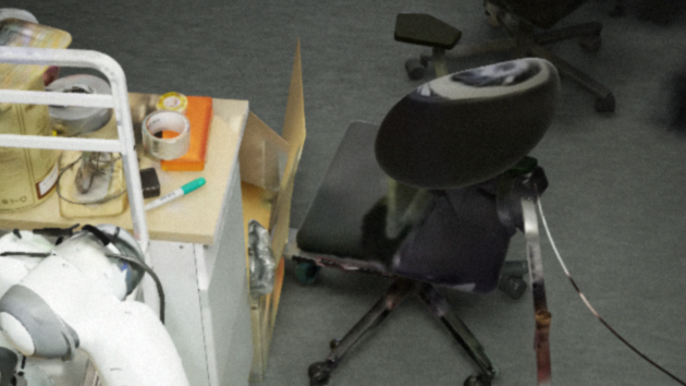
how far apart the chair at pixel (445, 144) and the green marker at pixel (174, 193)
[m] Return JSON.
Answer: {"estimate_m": 0.62}
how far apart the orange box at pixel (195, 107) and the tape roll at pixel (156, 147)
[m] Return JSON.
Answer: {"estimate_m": 0.17}
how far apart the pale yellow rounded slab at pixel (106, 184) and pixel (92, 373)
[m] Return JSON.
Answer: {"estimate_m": 0.46}
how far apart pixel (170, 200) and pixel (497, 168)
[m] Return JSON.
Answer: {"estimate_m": 0.80}
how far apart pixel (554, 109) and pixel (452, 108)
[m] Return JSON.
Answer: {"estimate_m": 0.32}
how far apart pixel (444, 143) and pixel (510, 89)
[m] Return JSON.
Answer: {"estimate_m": 0.19}
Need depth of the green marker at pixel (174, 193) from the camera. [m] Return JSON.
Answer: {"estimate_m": 2.71}
